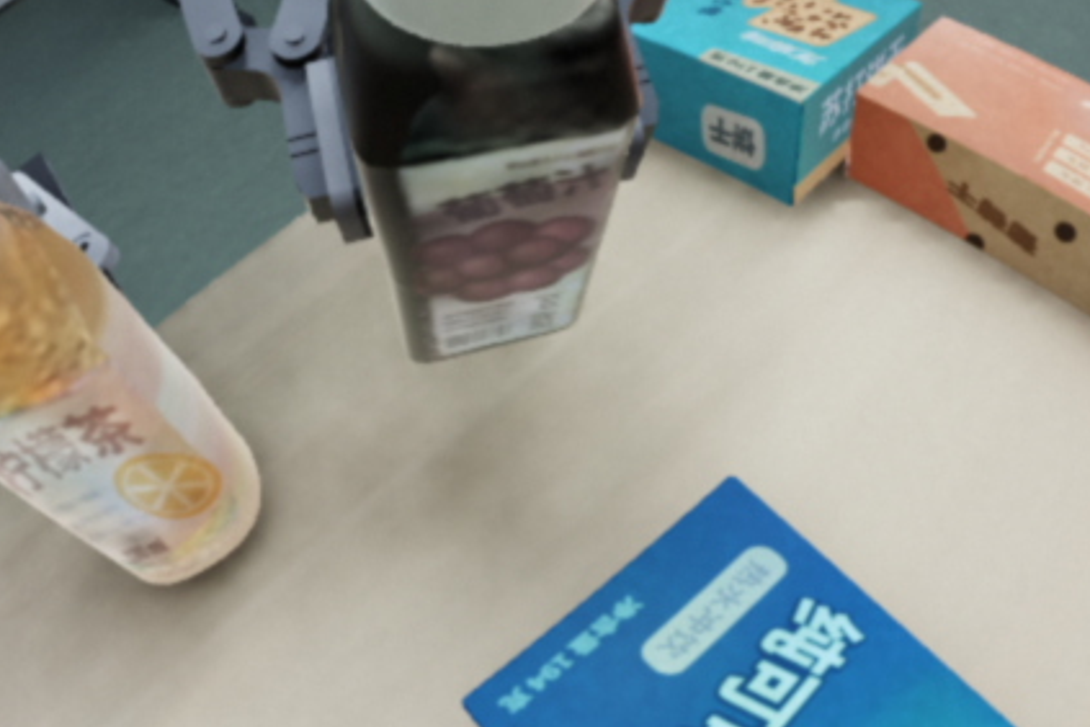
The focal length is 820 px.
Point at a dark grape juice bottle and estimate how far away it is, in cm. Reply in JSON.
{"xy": [467, 225], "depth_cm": 16.6}
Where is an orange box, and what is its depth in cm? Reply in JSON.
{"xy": [1019, 125], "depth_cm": 29.0}
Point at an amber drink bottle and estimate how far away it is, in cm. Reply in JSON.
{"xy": [161, 488], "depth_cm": 22.3}
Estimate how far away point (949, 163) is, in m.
0.297
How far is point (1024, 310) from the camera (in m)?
0.294
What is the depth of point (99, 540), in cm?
22.5
